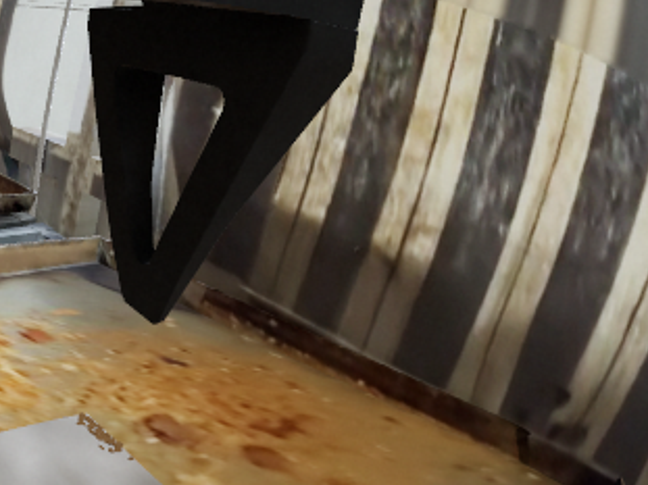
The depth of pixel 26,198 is 0.45 m.
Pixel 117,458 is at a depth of 0.18 m.
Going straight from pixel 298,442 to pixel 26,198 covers 0.40 m.
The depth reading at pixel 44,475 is 0.15 m.
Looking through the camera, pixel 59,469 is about 0.16 m away.
